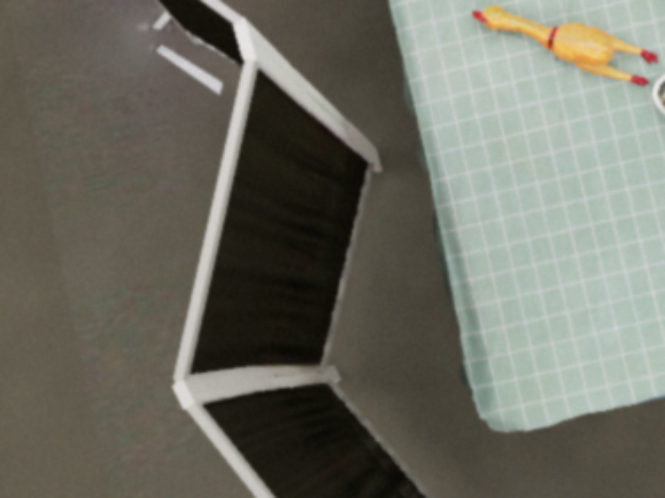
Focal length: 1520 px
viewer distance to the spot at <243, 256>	2.24 m
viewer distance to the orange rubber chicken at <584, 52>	2.66 m
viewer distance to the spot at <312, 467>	2.40 m
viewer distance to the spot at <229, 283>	2.18 m
